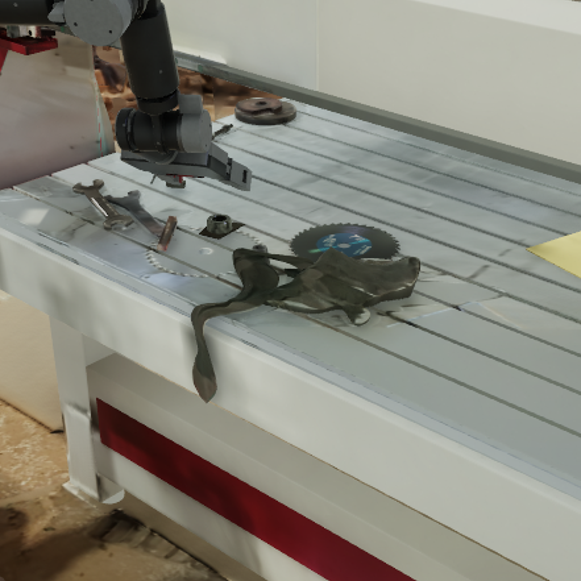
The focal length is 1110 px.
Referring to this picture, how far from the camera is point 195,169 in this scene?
1.728 meters

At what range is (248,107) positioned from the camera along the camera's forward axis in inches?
98.53

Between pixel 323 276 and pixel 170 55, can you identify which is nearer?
pixel 170 55

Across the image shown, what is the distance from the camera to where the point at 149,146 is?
1534mm

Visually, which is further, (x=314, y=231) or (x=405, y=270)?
(x=314, y=231)

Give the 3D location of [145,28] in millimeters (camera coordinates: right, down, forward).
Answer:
(-182, -331, 1412)

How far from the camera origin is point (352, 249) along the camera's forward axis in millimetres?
1891

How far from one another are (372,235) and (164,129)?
544mm

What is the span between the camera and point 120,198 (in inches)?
82.35

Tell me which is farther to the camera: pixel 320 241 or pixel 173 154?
pixel 320 241

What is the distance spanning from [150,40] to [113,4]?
0.139 meters

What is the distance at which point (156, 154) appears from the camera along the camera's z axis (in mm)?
1628

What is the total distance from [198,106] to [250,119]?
3.218ft

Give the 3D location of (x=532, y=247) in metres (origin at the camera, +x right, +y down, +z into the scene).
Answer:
(0.421, -0.076, 1.906)

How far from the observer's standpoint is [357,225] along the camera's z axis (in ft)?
6.491

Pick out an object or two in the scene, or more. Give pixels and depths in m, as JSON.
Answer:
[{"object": "brown cam disc", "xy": [260, 106], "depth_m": 2.511}, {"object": "dark olive cloth", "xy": [336, 287], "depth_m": 1.719}, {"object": "dark flat wrench", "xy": [150, 223], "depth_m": 1.990}, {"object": "open-end wrench", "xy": [92, 194], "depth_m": 2.098}]

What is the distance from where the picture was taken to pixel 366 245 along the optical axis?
6.249 ft

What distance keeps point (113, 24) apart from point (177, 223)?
2.252 feet
